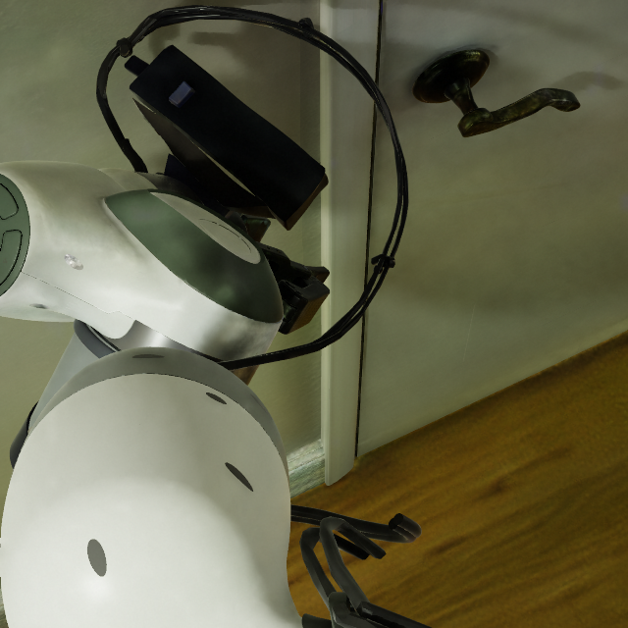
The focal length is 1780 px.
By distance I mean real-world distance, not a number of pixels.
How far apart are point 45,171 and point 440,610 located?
1379 millimetres

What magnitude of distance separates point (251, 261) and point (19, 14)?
0.273 meters

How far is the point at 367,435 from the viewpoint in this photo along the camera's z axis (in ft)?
7.261

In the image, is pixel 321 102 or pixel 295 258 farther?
pixel 295 258

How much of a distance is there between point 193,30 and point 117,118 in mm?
95

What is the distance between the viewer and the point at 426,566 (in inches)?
87.67

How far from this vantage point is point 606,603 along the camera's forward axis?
220.8 centimetres

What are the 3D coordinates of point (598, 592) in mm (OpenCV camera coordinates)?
(352, 345, 2213)

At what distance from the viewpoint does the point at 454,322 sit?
1990 mm

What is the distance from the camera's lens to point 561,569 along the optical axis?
2.225 m

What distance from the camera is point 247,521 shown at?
61.9 centimetres

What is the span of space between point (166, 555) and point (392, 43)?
0.819 meters

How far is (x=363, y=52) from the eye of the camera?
1.315 meters

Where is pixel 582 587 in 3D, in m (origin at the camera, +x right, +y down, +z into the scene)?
(0.333, 0.339, 2.216)

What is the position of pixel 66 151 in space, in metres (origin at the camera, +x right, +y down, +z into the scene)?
(-0.176, -0.115, 1.267)

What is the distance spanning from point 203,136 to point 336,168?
412 mm

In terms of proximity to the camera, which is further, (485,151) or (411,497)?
(411,497)

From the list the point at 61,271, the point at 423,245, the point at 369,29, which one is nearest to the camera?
the point at 61,271

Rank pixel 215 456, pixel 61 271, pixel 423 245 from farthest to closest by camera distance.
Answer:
pixel 423 245 > pixel 61 271 > pixel 215 456

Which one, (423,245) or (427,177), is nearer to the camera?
(427,177)

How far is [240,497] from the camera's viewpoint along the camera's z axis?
24.61 inches

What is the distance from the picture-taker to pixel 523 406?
230.7 centimetres

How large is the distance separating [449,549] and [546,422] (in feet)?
0.696
